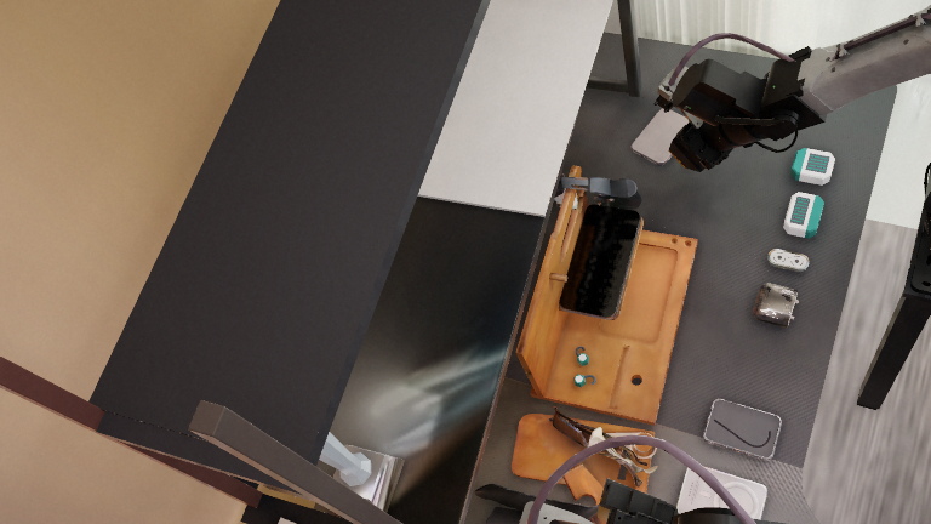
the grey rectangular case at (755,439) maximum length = 0.1 m.
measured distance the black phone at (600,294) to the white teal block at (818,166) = 0.4 m.
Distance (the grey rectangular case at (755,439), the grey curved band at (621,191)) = 0.4 m.
